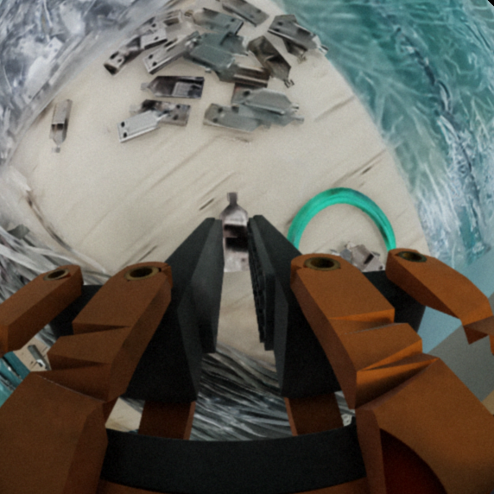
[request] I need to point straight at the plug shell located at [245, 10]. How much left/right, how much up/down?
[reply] 0.6 cm to the right, then 13.2 cm up
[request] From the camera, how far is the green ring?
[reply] 12.8 cm
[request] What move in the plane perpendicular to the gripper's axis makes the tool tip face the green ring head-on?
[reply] 3.4 cm to the right, then 0.6 cm up
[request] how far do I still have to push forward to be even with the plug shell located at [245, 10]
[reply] 2.7 cm
